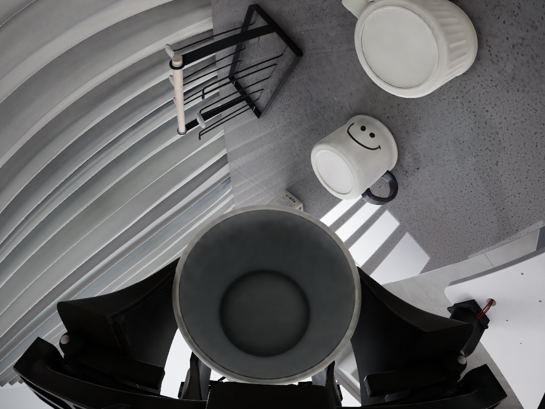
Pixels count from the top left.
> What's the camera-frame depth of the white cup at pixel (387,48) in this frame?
It's 13 cm away.
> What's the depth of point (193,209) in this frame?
It's 108 cm away.
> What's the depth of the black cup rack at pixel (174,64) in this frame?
It's 26 cm away.
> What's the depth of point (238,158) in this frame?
It's 84 cm away.
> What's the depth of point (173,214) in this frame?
It's 96 cm away.
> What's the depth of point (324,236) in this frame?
It's 12 cm away.
